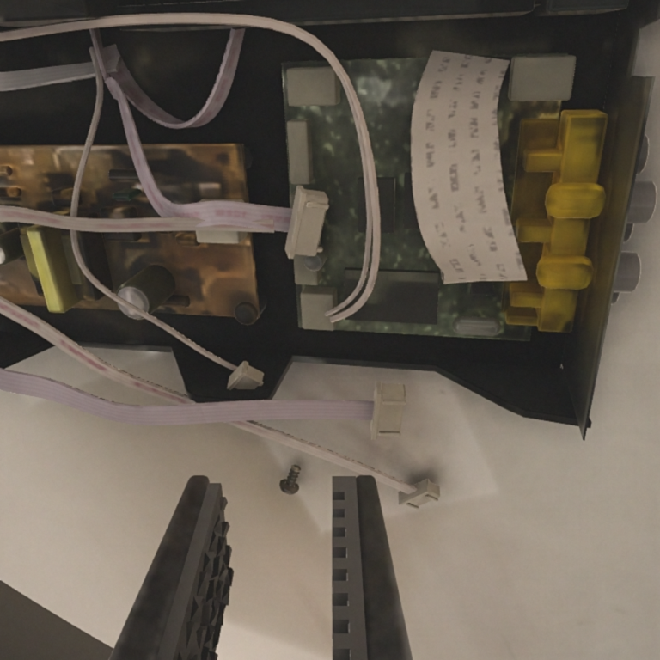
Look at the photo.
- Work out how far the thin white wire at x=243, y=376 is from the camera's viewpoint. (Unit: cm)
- 13.5 centimetres.
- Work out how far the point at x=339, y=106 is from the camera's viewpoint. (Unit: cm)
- 12.0 centimetres.
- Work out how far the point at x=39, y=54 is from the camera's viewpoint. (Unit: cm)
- 13.3 centimetres.
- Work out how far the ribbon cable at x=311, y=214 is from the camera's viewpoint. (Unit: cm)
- 11.4 centimetres.
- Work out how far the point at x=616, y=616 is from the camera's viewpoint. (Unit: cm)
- 18.0 centimetres.
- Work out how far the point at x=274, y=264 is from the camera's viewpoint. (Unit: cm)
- 14.5 centimetres.
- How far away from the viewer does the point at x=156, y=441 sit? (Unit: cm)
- 18.5 centimetres.
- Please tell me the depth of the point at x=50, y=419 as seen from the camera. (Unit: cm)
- 19.0 centimetres.
